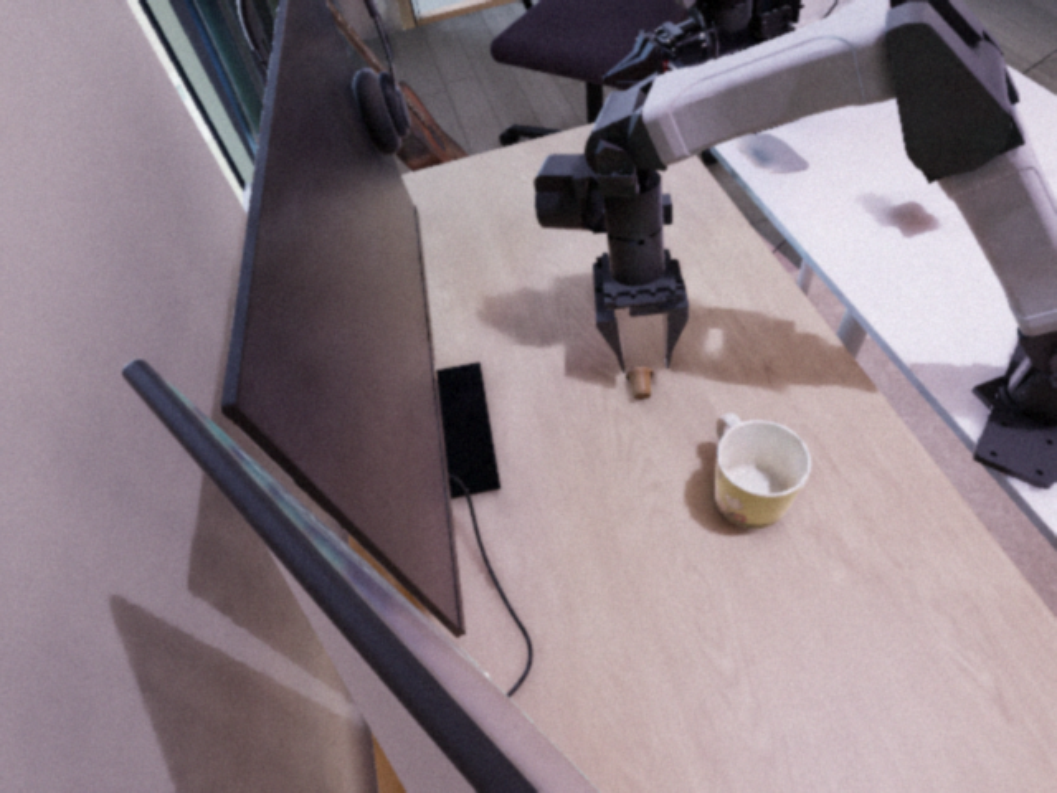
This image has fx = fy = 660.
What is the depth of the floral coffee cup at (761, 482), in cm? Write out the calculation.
True size ≈ 10.4 cm
Edges: (760, 528), (764, 421)
Size in the image = √((764 - 760)² + (528 - 421)²) = 107 px
Depth = focal length × true size / size in the image = 660 × 10.4 / 107 = 64.1 cm
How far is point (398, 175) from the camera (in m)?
0.77
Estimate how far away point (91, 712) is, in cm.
27.7
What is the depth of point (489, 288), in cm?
89.5
